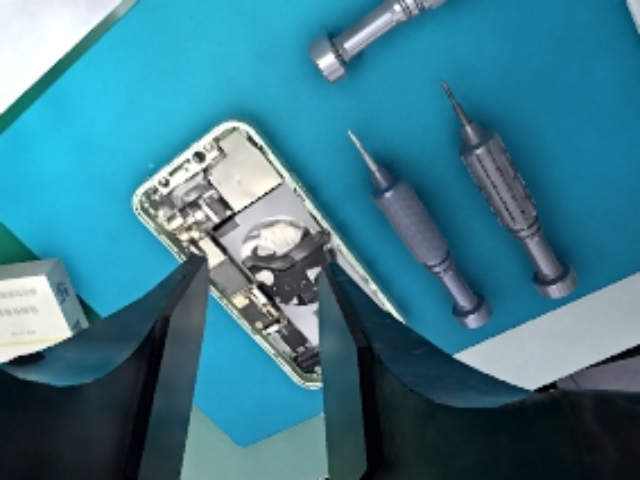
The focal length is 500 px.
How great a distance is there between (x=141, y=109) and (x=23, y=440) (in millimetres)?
193

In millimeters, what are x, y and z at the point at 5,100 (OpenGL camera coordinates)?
(-140, 62, -210)

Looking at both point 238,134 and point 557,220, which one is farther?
point 557,220

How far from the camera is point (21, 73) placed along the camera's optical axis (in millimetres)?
204

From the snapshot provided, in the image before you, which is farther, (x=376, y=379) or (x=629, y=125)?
(x=629, y=125)

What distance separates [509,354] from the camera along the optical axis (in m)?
0.279

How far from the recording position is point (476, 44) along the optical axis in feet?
0.660

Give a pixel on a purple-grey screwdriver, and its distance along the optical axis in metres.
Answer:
(428, 243), 0.226 metres

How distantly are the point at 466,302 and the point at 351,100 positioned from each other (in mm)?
108

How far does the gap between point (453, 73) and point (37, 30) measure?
0.169 meters

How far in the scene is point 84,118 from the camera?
0.699 ft

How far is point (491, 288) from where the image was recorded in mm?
257

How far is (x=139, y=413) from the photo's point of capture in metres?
0.080

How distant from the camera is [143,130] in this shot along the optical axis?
21.6cm

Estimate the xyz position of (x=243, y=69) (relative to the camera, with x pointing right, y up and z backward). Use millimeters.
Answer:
(-32, 70, -204)

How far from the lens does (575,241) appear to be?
244 mm

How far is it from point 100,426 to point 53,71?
19.4 cm

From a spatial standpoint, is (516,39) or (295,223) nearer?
(516,39)
